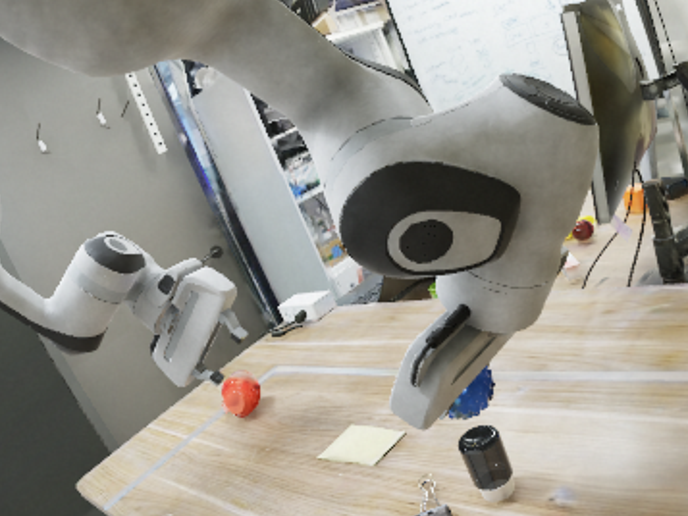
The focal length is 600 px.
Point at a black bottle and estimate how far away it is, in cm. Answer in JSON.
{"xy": [484, 463], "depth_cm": 60.6}
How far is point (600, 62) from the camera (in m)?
0.91
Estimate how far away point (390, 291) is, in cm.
142.1
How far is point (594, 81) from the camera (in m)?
0.89
